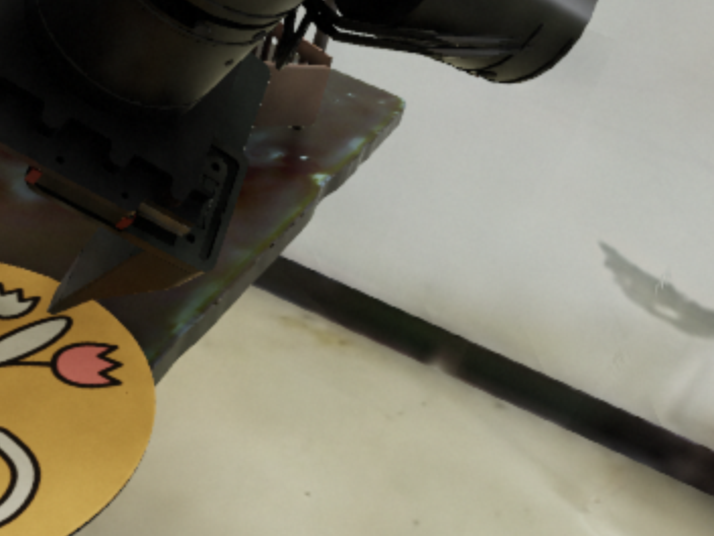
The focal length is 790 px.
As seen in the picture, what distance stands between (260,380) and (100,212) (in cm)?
116.3

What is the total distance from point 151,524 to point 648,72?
3.190 ft

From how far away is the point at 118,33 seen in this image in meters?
0.208

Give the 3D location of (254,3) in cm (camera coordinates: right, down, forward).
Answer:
(-2.5, -6.4, 19.6)

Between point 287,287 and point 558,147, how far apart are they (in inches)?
23.75

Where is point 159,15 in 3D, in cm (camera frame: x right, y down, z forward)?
(-4.8, -6.2, 19.9)

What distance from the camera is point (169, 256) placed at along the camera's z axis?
0.255m

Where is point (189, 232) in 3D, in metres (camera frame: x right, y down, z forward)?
(-0.054, -0.011, 0.261)

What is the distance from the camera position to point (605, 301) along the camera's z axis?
136.2 cm

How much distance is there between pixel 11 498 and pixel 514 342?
1275 millimetres

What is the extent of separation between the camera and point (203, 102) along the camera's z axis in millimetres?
260

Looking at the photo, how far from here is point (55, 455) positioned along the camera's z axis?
272 mm

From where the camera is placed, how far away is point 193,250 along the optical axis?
0.260m

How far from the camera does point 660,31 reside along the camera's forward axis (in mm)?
1149

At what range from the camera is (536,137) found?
128.1 cm

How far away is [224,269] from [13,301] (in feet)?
0.324

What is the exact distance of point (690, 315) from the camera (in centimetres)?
131.9
